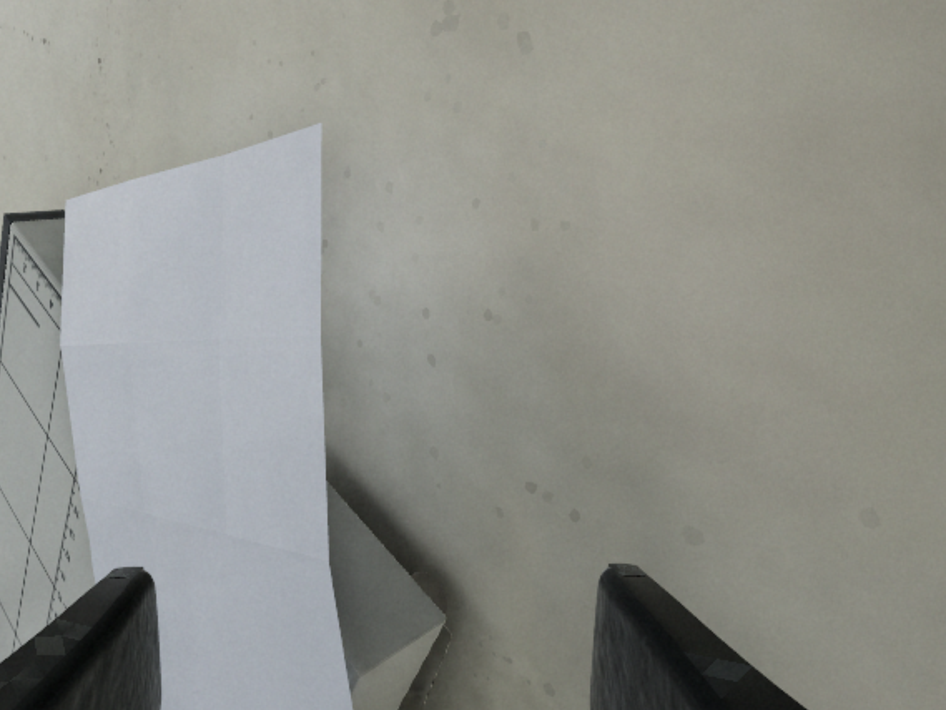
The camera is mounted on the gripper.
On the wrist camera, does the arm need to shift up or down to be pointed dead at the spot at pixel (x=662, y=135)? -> up
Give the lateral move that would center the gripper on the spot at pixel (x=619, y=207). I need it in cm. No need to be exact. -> right by 4 cm
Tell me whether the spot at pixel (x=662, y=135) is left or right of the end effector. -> right
